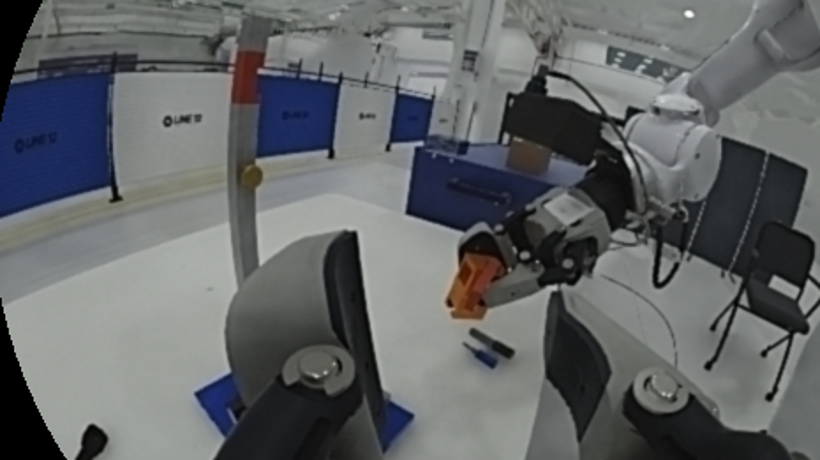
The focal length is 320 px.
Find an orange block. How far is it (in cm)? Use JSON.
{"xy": [461, 295], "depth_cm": 24.7}
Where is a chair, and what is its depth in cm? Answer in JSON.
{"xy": [783, 311], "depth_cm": 91.2}
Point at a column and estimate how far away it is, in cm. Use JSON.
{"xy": [244, 230], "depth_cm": 16.5}
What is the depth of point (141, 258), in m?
0.32
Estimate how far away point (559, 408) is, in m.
1.01
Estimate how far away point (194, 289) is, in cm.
31.0
